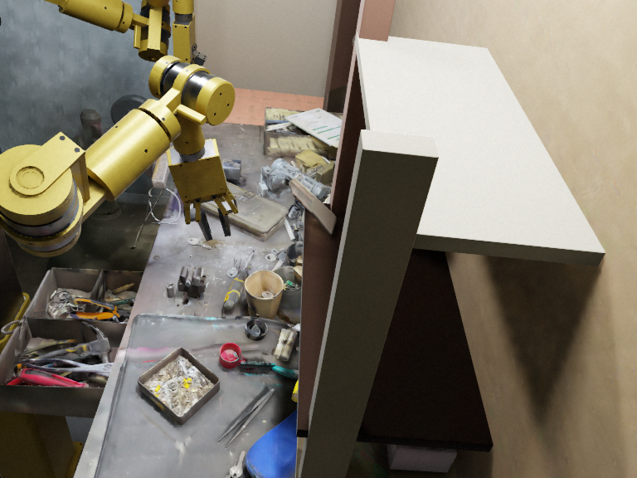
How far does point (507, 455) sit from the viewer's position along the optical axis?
1.784ft

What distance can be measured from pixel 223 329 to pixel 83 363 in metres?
0.287

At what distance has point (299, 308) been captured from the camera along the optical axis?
111.7 cm

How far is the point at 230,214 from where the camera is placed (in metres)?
1.261

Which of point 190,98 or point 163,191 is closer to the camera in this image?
point 190,98

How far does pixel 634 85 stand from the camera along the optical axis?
0.395 metres

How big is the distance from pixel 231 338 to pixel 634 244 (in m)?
0.773

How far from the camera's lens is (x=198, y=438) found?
87.9 cm

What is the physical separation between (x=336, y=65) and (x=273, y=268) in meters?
1.814

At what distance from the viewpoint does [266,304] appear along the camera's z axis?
40.65 inches

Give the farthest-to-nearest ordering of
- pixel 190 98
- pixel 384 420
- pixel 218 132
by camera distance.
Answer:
pixel 218 132
pixel 190 98
pixel 384 420

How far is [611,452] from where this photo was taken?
383 millimetres

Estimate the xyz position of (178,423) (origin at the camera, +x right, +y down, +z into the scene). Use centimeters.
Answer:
(-21.7, 28.7, 88.7)

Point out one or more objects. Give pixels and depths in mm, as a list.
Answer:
- flat box (270,217): 1267 mm
- brown cup (267,310): 1048 mm
- slip joint pliers (102,367): 1057 mm
- orange pliers (73,314): 1088 mm

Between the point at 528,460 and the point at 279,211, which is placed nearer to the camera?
the point at 528,460

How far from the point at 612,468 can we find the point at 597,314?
0.342 feet

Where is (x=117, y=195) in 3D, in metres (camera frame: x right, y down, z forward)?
(-0.248, -0.054, 0.704)

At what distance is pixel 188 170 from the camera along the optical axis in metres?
0.927
